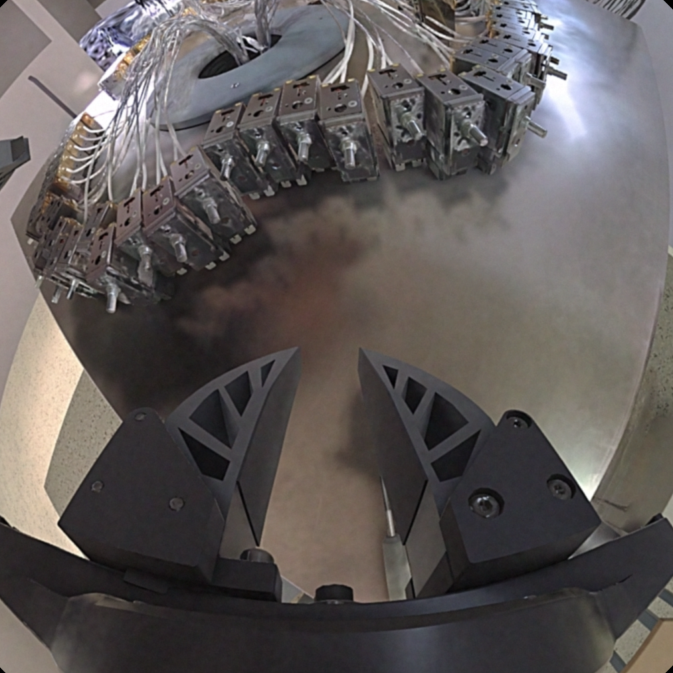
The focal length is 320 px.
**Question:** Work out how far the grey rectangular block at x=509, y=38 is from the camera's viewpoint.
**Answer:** ~132 mm

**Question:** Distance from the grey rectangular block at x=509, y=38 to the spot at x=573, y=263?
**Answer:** ~164 mm

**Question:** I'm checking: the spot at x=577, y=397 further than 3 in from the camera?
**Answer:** yes

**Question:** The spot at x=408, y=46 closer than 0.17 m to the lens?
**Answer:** no

